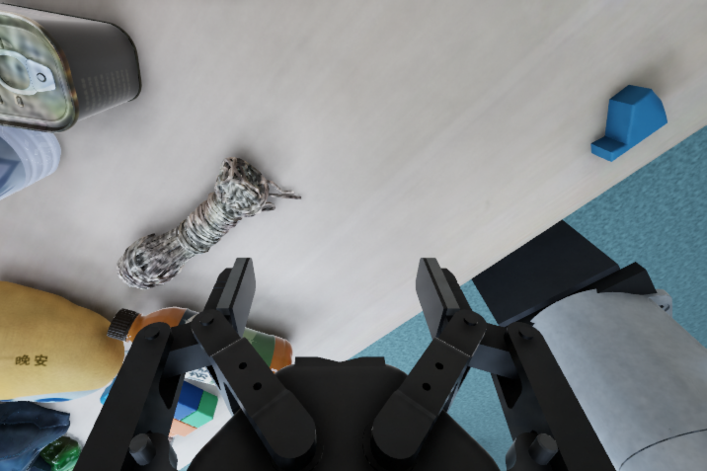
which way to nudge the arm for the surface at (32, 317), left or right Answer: left
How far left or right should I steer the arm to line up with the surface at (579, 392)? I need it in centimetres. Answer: right 25.2 cm
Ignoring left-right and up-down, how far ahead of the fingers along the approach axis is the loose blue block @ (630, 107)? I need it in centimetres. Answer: 11.1 cm
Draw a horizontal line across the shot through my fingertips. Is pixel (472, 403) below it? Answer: yes
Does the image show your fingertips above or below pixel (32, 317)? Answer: above
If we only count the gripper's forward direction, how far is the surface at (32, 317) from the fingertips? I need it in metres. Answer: 0.079 m
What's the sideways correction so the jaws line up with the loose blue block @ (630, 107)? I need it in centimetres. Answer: right 21.7 cm
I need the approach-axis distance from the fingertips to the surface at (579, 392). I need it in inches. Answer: 1.9 in
